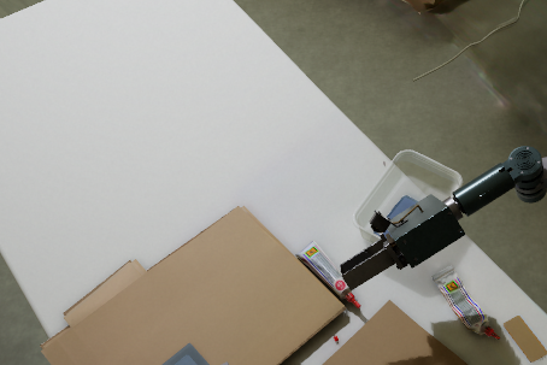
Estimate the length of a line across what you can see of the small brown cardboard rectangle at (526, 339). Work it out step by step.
Physical size ≈ 7.0 cm
Edges: (511, 319), (539, 357)
Apparent size = √((539 − 511)² + (357 − 319)²) = 47 px
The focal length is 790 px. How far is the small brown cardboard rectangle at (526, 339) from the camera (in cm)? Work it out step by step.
Distance = focal length × physical size ÷ apparent size = 790 × 7.0 ÷ 47 = 117.7 cm
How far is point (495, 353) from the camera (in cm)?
115.8
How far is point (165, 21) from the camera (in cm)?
157.1
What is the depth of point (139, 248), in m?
1.250
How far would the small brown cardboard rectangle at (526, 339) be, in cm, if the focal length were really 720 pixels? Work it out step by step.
Distance = focal length × physical size ÷ apparent size = 720 × 7.0 ÷ 47 = 107.2 cm
